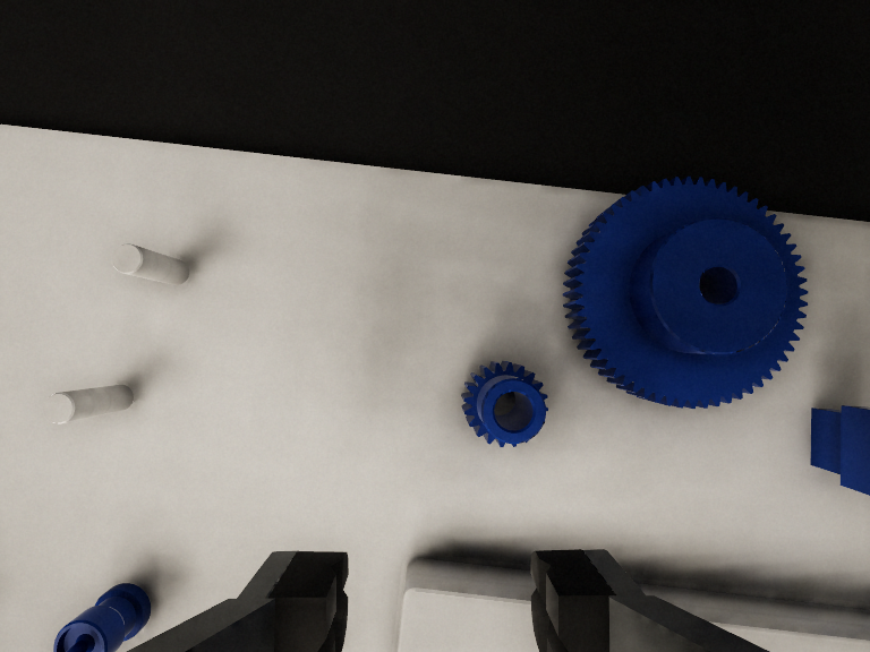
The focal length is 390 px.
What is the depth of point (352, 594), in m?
0.111
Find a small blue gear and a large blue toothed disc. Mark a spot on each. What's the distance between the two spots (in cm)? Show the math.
Small blue gear: at (526, 414), depth ≈ 9.9 cm
Large blue toothed disc: at (653, 306), depth ≈ 9.5 cm
Gap in the image plane ≈ 4.0 cm
Depth gap = 9.9 − 9.5 = 0.4 cm
Straight-line distance = √(gap in the image plane² + depth gap²) = √(4.0² + 0.4²) = 4.0 cm
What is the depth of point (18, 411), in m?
0.114
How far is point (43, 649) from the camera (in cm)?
11.1
